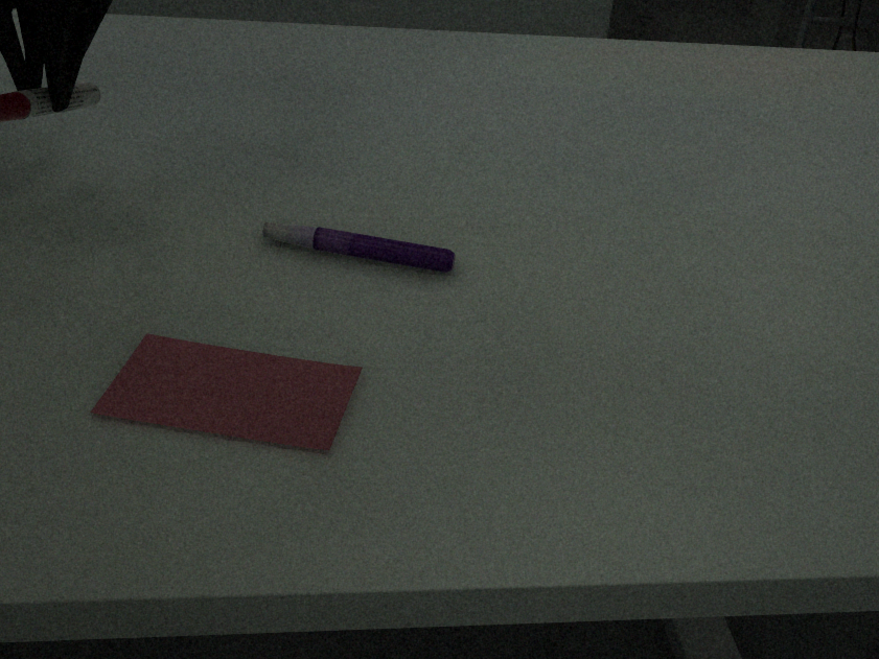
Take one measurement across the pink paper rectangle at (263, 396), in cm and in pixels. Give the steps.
True size ≈ 12.3 cm
Edges: (118, 373), (345, 409)
Size in the image = √((345 − 118)² + (409 − 373)²) = 230 px
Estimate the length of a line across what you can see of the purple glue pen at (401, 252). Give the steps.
True size ≈ 9.3 cm
Edges: (313, 237), (454, 262)
Size in the image = √((454 − 313)² + (262 − 237)²) = 143 px
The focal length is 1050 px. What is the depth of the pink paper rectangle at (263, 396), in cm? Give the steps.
Distance from the camera = focal length × true size / size in the image = 1050 × 12.3 / 230 = 56.2 cm
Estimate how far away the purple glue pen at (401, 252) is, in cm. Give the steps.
Distance from the camera = focal length × true size / size in the image = 1050 × 9.3 / 143 = 68.3 cm
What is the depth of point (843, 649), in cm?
109.1
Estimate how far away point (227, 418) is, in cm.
53.3
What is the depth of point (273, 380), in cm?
56.3
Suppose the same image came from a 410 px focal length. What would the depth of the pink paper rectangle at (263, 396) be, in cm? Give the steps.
Distance from the camera = focal length × true size / size in the image = 410 × 12.3 / 230 = 21.9 cm
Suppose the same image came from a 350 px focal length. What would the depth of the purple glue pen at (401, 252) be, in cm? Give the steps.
Distance from the camera = focal length × true size / size in the image = 350 × 9.3 / 143 = 22.8 cm
